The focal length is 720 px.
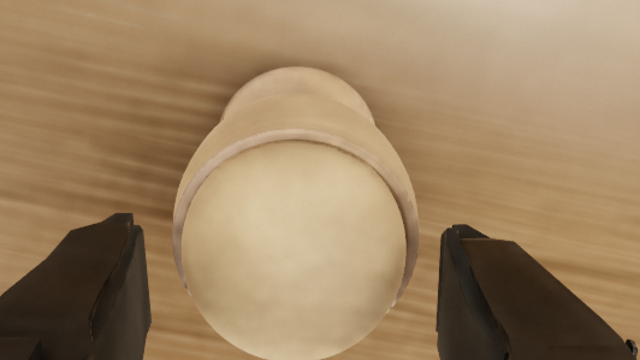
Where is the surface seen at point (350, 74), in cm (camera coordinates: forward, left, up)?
(18.1, -0.8, 2.7)

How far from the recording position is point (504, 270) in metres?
0.110

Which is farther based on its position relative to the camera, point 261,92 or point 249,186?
point 261,92

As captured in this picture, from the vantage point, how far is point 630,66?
0.596 ft

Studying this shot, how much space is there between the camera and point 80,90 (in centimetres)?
18.1

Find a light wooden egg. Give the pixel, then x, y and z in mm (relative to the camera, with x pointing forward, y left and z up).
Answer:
[266, 263], at (114, 9, -13)

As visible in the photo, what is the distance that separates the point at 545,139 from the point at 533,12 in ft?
0.110

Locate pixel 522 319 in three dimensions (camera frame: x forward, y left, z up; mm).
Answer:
(97, -27, -19)

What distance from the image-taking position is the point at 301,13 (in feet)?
0.573

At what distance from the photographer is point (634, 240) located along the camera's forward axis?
201 millimetres

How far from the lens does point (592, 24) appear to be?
0.177m

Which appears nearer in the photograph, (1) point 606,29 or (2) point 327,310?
(2) point 327,310

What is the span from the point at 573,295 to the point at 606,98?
3.82 inches

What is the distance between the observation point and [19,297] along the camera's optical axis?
97 millimetres

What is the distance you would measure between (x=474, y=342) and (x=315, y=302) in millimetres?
27

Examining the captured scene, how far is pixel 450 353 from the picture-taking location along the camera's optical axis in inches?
4.52

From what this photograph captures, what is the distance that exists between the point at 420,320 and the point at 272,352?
95mm

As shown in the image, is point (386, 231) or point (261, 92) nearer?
point (386, 231)
